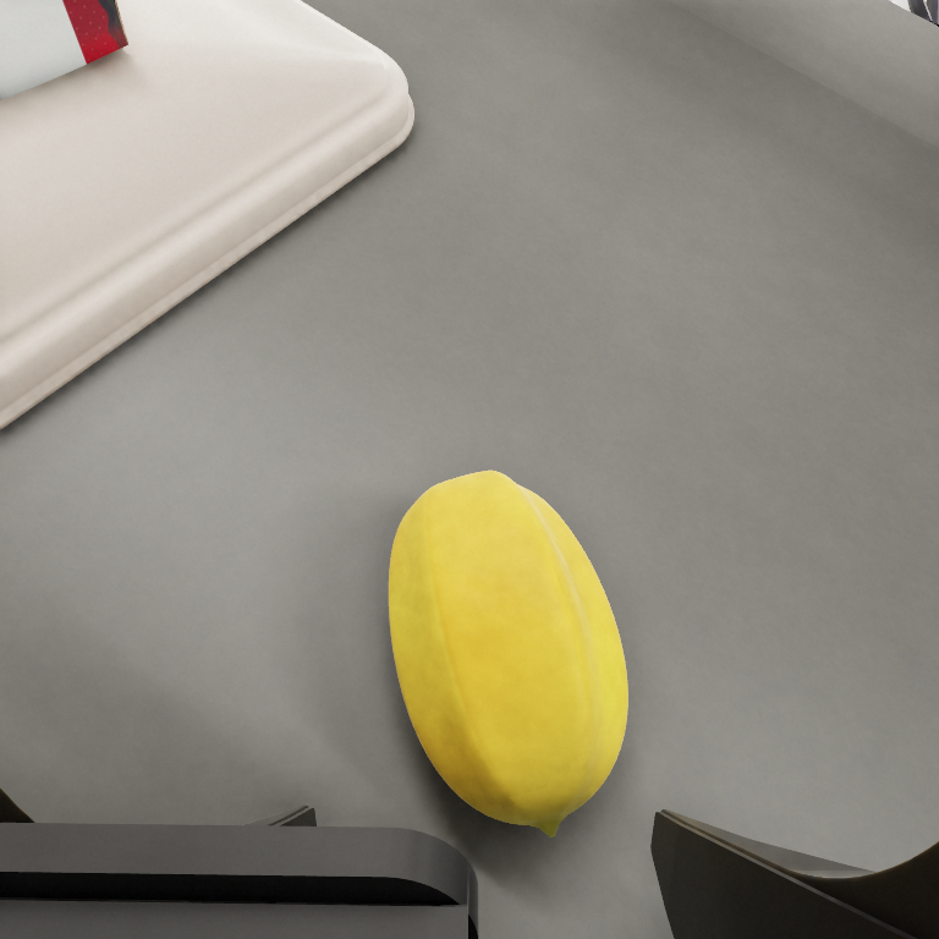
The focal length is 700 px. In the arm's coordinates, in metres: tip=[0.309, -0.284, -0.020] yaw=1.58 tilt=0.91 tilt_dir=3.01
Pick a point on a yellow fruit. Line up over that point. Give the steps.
Yellow fruit: pixel (479, 552)
Going straight down, the gripper lands at: (465, 828)
Gap right in the image ~ -0.006 m, ignoring height (the point only appears right of the landing spot because of the viewpoint)
Gap up in the image ~ 0.053 m
Image right, in the arm's axes = (cos(yaw), sin(yaw)) = (cos(1.58), sin(1.58)) = (-0.009, 1.000)
Image up, in the arm's axes = (-sin(yaw), cos(yaw)) = (-1.000, -0.009)
Move = gap right * image right + gap up * image up = -0.006 * (-0.009, 1.000) + 0.053 * (-1.000, -0.009) = (-0.053, -0.006) m
Goal = tip + move = (0.309, -0.284) + (-0.053, -0.006) = (0.256, -0.290) m
Length of the move = sqrt((-0.053)**2 + (-0.006)**2) = 0.053 m
Lined up already (within 0.02 m)? 0.053 >= 0.02, so no
